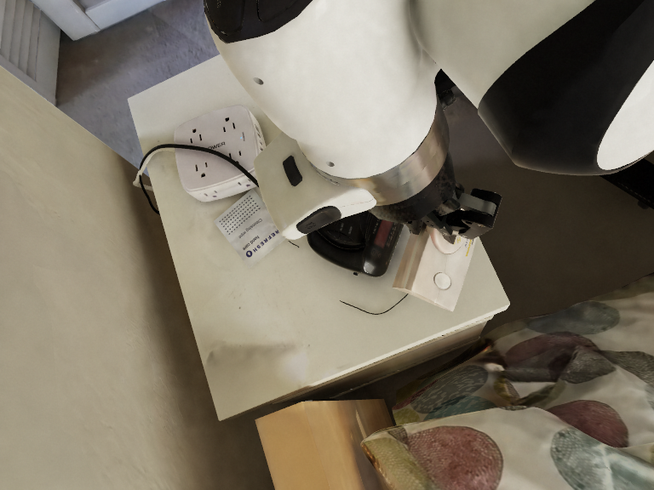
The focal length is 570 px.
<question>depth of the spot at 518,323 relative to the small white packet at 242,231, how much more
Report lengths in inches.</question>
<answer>13.2 inches</answer>
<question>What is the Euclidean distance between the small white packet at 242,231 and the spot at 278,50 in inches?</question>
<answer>19.2 inches</answer>
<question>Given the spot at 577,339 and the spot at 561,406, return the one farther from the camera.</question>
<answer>the spot at 577,339</answer>
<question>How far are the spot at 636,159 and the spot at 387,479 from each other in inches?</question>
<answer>19.8 inches</answer>
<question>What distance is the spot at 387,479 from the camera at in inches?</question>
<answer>25.2 inches</answer>
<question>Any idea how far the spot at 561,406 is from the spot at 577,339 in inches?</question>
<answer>6.8 inches</answer>
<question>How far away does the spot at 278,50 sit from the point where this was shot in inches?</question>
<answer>8.9 inches</answer>
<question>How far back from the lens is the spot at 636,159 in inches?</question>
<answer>9.5 inches</answer>
